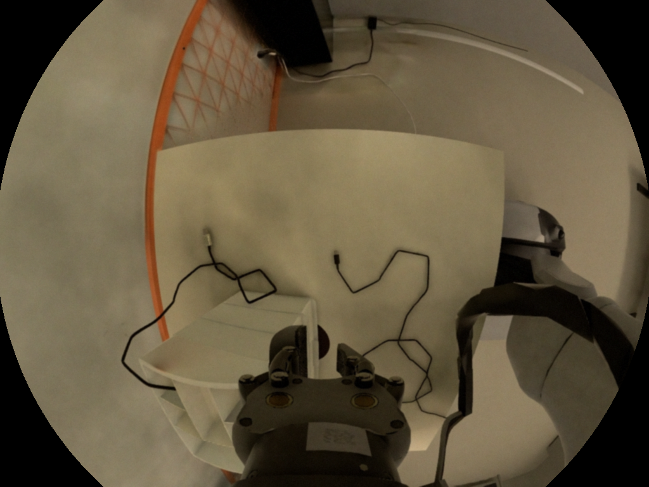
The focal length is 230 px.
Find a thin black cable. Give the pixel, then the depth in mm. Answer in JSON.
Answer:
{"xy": [336, 259], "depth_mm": 384}

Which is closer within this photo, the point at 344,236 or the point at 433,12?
the point at 344,236

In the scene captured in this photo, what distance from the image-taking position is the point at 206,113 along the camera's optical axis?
2.096 feet

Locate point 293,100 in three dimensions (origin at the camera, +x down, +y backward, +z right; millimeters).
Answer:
(-795, -1080, -171)

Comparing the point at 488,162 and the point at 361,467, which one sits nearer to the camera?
the point at 361,467

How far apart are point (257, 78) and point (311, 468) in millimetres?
1282

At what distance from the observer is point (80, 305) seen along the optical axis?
0.899ft

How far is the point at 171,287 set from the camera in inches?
19.14

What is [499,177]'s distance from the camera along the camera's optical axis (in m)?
0.310

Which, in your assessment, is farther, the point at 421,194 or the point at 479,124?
the point at 479,124

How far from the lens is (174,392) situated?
21.2cm

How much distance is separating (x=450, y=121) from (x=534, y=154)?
0.592 metres

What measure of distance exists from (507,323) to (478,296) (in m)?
1.028

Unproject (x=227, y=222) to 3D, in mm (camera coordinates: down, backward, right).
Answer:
(-42, -422, -194)

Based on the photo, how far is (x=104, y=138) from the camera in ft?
0.985

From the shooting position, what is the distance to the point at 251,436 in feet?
0.199

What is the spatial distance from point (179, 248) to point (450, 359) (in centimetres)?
65.2

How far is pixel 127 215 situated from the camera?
0.415 meters
